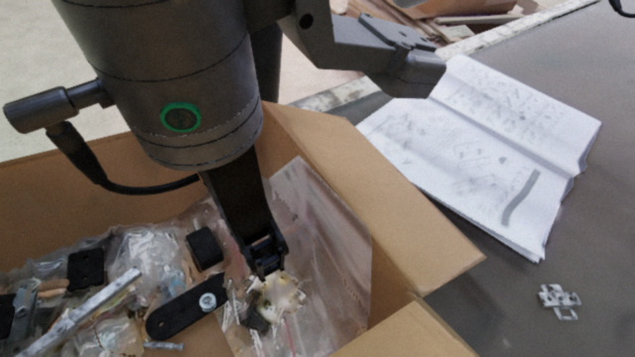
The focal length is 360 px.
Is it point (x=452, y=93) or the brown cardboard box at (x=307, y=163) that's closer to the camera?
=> The brown cardboard box at (x=307, y=163)
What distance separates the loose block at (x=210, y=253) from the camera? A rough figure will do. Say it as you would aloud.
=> Thirty-five centimetres
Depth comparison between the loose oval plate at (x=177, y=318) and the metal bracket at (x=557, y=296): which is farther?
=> The metal bracket
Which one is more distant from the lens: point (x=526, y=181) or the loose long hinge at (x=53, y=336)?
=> Point (x=526, y=181)
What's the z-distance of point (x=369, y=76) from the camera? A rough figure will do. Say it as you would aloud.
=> Twenty centimetres
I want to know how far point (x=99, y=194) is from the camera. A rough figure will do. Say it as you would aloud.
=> Thirty-three centimetres
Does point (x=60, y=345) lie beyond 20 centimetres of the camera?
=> Yes
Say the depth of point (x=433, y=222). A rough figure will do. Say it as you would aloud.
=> Thirty-four centimetres
